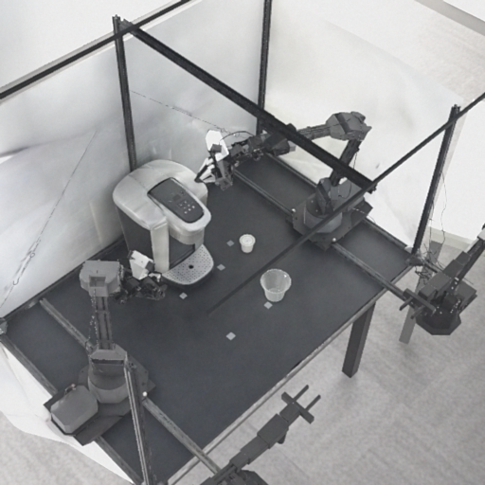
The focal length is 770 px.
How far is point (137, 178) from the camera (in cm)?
239.4
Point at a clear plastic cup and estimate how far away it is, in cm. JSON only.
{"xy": [271, 279], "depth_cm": 250.4}
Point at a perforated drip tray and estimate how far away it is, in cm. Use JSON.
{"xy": [197, 267], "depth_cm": 253.6}
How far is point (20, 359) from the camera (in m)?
2.306
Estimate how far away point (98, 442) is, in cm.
214.1
